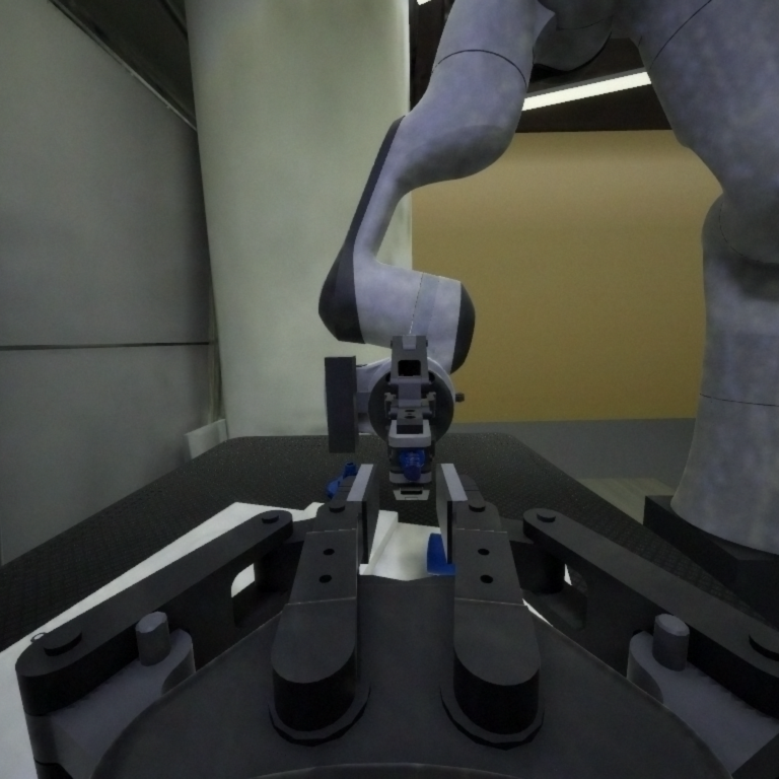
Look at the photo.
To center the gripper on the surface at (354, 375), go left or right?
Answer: left
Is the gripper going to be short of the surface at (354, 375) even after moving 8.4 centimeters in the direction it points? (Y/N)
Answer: Y.
